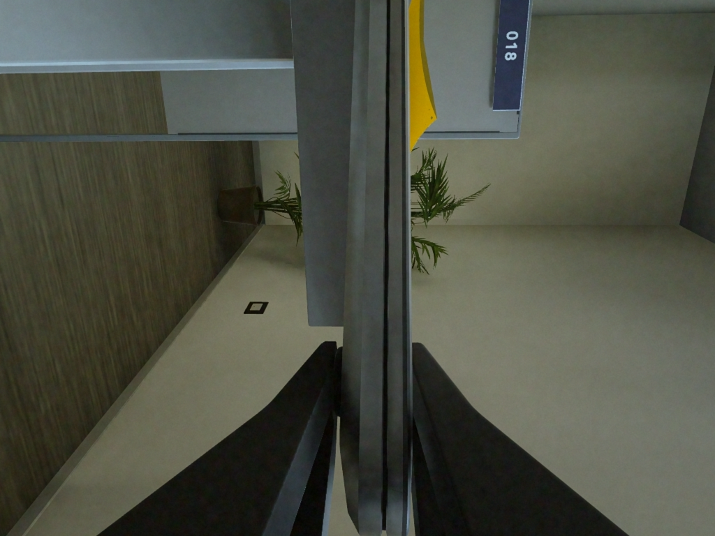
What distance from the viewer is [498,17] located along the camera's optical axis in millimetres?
927

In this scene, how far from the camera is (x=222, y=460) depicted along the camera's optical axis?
0.212 feet

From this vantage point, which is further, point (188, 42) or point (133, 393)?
point (133, 393)

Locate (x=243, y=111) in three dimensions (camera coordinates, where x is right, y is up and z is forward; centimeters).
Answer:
(-22.2, 30.4, 100.9)

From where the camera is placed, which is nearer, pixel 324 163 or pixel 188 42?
pixel 324 163

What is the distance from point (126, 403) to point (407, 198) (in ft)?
5.961

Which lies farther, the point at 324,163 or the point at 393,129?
the point at 324,163

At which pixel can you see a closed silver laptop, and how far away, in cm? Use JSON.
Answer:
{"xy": [365, 444], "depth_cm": 7.7}

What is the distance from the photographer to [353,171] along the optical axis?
100 millimetres

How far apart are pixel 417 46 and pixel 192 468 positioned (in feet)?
0.615

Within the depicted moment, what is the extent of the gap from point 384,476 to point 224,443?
0.024m

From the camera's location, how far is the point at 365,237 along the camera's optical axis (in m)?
0.089

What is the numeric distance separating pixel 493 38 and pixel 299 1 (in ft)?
2.825

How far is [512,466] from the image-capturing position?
0.207ft

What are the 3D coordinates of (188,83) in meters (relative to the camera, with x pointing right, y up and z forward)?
(-0.323, 0.354, 0.996)

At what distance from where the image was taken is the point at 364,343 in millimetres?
83

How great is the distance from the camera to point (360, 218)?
0.301 feet

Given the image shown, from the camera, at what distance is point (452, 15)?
0.931m

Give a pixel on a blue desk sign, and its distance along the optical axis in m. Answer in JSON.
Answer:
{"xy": [512, 19], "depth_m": 0.916}
